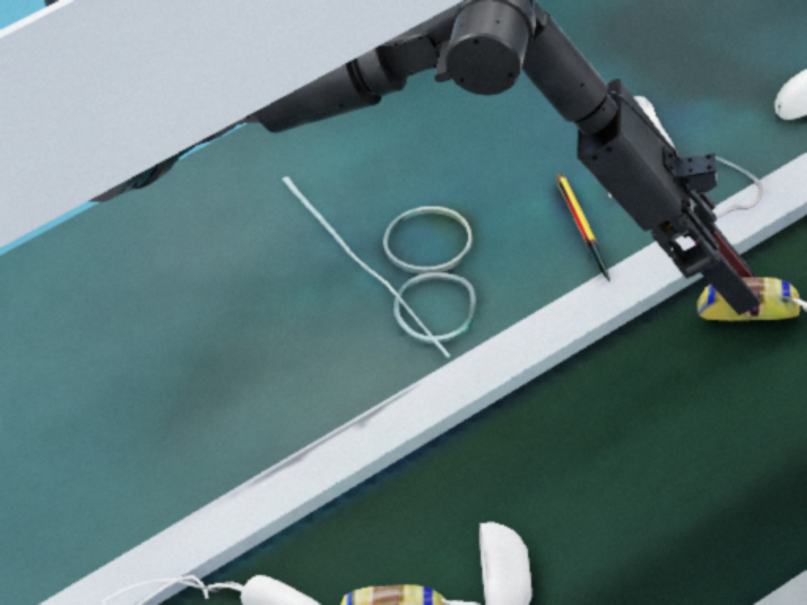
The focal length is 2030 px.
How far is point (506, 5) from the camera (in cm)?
159.5
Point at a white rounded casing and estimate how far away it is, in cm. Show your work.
Pixel: (497, 560)
Edges: (482, 565), (527, 562)
Size in pixels = √((527 - 482)² + (565 - 562)²) = 45 px
Real size ≈ 3.9 cm
Depth = focal length × real size / size in pixels = 2030 × 3.9 / 45 = 175.9 cm
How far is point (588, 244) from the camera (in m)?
1.88
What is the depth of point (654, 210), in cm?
170.9
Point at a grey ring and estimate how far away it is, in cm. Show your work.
Pixel: (451, 213)
Edges: (383, 240), (472, 240)
Size in pixels = 472 - 383 = 89 px
Real size ≈ 8.5 cm
Depth = focal length × real size / size in pixels = 2030 × 8.5 / 89 = 193.9 cm
